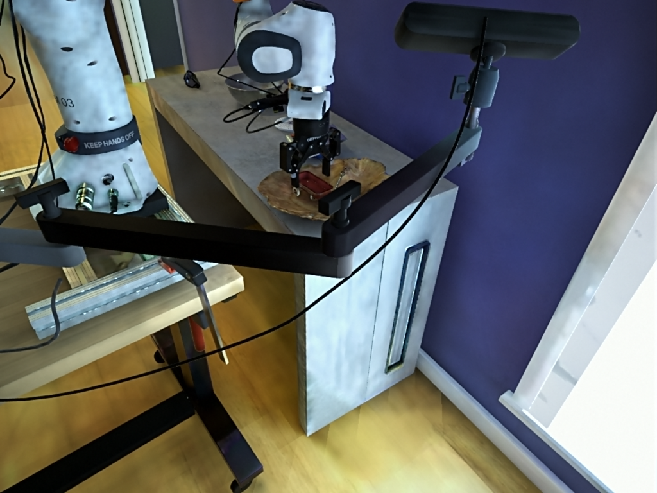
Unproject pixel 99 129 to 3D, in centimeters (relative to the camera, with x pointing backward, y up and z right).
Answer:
(-72.3, 19.6, -38.6)

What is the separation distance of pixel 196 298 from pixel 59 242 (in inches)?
14.83

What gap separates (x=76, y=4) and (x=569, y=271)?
1.005 m

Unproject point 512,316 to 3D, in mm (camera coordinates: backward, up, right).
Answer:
(-1114, -181, 478)

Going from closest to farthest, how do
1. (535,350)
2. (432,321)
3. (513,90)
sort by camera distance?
(513,90), (535,350), (432,321)

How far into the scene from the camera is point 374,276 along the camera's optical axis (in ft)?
3.504

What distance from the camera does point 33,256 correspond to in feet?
1.154

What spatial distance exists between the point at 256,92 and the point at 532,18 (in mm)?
1087

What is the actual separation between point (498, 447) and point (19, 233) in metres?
1.384

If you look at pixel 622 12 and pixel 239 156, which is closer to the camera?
pixel 622 12

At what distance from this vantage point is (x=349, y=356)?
121.4 centimetres

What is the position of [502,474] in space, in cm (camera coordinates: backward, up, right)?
(-125.7, -66.6, 50.8)

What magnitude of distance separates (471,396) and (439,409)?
11.6 cm

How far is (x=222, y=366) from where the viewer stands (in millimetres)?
1531

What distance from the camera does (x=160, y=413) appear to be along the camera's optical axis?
4.111 ft

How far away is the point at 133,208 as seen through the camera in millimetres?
788

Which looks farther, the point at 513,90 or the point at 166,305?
the point at 513,90

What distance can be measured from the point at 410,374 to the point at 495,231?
2.226ft

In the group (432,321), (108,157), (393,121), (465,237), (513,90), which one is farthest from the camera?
(432,321)

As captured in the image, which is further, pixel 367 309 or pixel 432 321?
pixel 432 321

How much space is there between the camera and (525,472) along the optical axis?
125.0 cm

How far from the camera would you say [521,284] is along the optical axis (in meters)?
1.054

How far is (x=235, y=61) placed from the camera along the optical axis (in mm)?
1957
